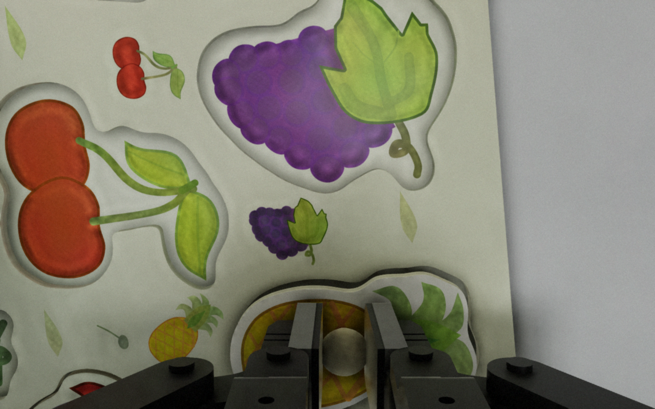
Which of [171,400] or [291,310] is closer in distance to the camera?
[171,400]

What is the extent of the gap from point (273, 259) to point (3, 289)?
77 mm

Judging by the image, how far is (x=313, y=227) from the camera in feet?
0.58

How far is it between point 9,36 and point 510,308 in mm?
157

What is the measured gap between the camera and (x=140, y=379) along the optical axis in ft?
0.38

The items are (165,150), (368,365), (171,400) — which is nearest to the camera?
(171,400)

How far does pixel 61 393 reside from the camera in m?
0.18

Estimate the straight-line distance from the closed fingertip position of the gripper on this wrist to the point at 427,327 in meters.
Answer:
0.03

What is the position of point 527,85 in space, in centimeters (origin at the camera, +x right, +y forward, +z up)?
(5.7, 18.0, 3.4)

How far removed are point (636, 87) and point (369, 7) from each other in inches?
3.14

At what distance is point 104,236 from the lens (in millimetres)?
181

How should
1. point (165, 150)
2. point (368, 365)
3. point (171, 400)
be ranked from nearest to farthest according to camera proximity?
1. point (171, 400)
2. point (368, 365)
3. point (165, 150)

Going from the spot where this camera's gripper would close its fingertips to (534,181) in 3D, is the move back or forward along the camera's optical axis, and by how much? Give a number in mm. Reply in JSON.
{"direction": "forward", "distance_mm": 19}

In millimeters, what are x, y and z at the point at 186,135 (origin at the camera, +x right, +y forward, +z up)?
(-39, 174, 19)

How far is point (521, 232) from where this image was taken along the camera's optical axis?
18.5cm

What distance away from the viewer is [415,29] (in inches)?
6.83

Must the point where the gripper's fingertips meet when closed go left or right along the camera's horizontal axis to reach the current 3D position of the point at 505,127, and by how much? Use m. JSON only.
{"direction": "right", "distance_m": 0.047}

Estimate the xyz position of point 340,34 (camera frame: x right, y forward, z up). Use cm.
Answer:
(0.4, 17.4, 4.7)

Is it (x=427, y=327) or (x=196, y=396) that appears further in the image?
(x=427, y=327)

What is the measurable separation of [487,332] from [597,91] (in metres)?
0.08

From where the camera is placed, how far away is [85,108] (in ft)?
0.58

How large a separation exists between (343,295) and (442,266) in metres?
0.03

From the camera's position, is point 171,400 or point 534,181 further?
point 534,181

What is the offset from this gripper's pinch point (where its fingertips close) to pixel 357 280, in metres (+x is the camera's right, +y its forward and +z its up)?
(0.004, 0.015, 0.016)

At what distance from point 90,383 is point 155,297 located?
1.27 inches

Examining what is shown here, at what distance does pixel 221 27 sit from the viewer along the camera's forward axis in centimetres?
17.0

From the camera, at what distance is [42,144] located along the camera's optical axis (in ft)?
0.58
